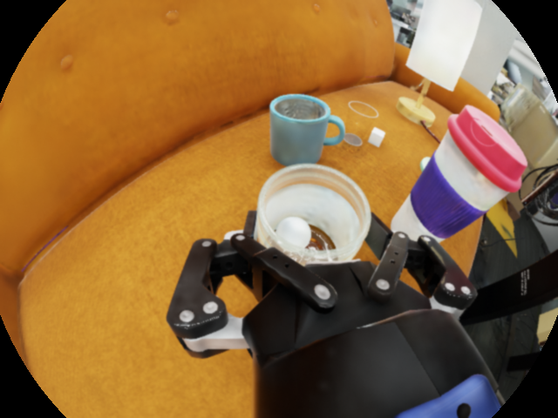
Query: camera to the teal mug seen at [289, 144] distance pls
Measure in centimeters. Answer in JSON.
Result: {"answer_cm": 26.1}
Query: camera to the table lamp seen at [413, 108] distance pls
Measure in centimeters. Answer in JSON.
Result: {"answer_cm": 42.1}
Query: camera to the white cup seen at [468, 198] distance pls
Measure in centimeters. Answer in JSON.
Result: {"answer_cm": 12.3}
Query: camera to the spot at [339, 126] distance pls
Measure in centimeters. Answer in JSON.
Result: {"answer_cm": 25.0}
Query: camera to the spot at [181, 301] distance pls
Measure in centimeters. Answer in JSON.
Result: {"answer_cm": 6.7}
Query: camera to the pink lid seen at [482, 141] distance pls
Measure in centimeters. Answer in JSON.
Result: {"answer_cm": 9.4}
